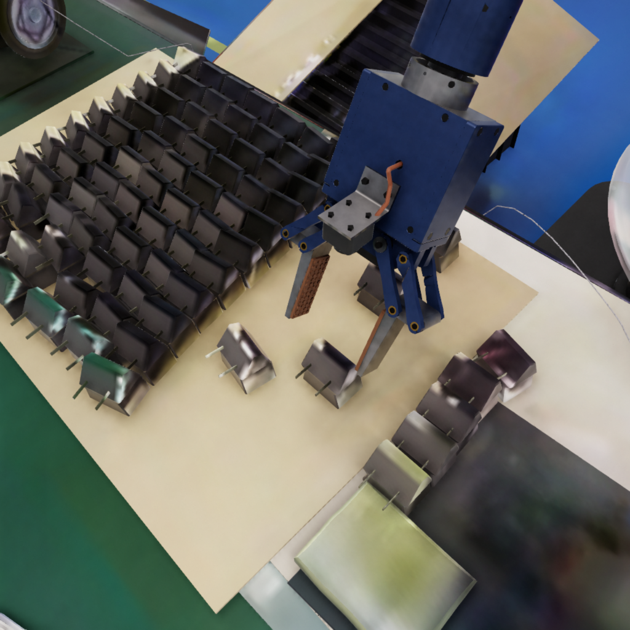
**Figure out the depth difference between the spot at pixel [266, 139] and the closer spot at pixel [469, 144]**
~303 mm

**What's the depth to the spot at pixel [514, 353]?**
~469 mm

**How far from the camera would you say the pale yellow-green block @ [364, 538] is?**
~416 mm

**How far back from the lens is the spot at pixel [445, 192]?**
~344 mm

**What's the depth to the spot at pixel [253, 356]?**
~472 mm

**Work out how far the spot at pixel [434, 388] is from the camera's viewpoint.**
~448 mm

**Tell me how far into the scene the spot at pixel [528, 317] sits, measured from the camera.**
~541 mm

